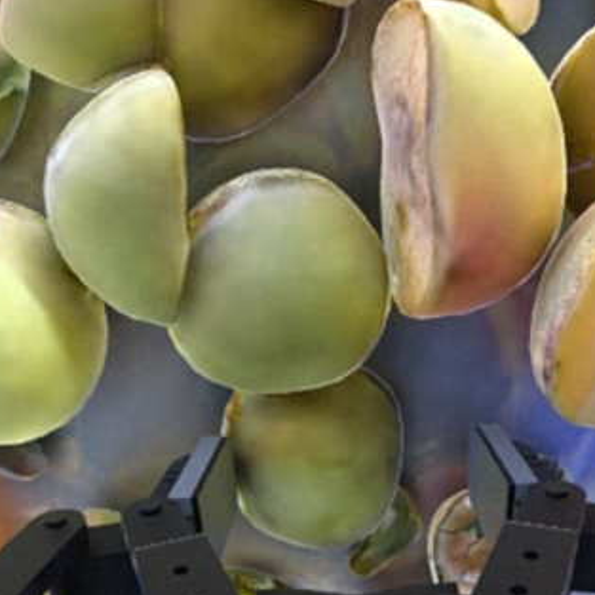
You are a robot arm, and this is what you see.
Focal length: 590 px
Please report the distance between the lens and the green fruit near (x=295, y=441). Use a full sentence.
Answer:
The distance between the lens and the green fruit near (x=295, y=441) is 14.3cm.
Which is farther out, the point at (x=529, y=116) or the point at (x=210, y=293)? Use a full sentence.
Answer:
Of the point at (x=529, y=116) and the point at (x=210, y=293), the more distant from the viewpoint is the point at (x=210, y=293).
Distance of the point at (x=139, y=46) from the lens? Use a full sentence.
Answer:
In camera coordinates, the point at (x=139, y=46) has a depth of 12.8cm.
